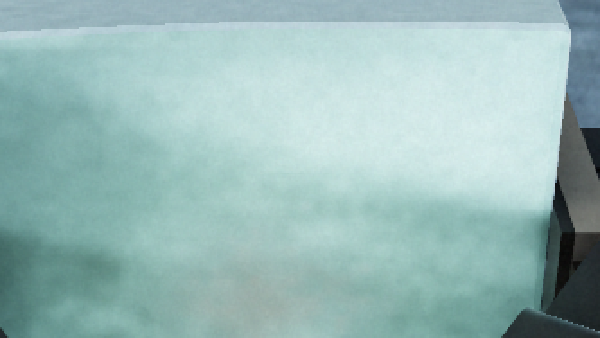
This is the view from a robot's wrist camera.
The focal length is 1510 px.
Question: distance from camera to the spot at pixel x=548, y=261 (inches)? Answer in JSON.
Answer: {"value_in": 7.3}

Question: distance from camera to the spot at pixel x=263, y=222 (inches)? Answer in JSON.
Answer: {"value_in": 7.1}

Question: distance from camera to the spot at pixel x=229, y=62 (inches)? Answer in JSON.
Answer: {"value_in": 6.7}

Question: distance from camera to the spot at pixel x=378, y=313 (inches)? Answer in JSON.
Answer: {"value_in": 7.4}

